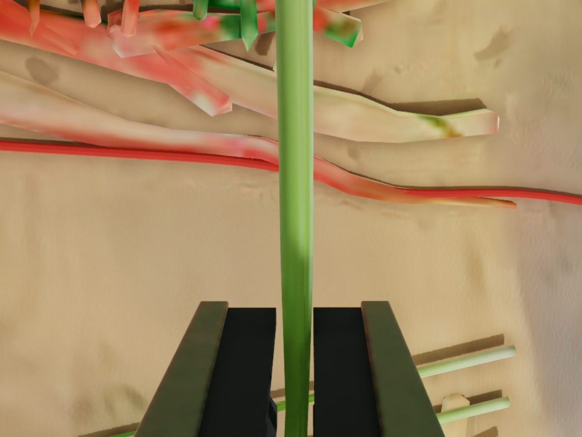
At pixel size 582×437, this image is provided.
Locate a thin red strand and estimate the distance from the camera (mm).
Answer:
[178,158], 290 mm

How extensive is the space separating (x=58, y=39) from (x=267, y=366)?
0.597 feet

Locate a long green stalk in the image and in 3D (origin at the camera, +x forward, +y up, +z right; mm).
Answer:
(291,138), at (112, 11, 0)

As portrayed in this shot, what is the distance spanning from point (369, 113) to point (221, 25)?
61 mm

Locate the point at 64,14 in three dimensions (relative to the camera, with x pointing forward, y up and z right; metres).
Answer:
(0.266, 0.065, -0.072)

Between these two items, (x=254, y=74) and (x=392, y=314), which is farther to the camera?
(x=254, y=74)

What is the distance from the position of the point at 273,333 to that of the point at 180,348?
0.56 inches

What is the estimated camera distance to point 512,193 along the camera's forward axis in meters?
0.335

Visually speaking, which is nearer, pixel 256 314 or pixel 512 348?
pixel 256 314

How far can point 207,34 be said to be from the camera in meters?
0.275

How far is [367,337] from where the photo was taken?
118 millimetres

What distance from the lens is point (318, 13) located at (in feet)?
0.935

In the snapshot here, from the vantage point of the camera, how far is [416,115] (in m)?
0.307

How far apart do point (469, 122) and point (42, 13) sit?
6.11 inches

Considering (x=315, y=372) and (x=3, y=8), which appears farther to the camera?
(x=3, y=8)

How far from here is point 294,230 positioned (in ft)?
0.378

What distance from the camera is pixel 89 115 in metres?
0.276

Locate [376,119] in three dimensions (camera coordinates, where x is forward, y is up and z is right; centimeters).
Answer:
(29.8, 3.5, 3.1)

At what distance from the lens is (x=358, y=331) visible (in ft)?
0.398
